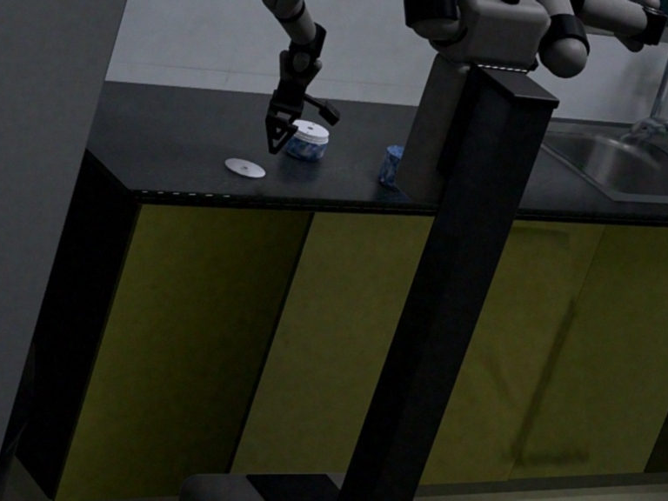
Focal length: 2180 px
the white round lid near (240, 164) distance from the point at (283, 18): 1.4 feet.
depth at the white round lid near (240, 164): 14.5 feet.
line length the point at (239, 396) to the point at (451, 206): 2.6 feet.
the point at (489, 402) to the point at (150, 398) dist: 3.0 feet.
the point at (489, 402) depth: 16.5 feet.
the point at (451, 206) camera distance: 13.3 feet.
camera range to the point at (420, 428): 13.7 feet.
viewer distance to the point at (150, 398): 14.7 feet.
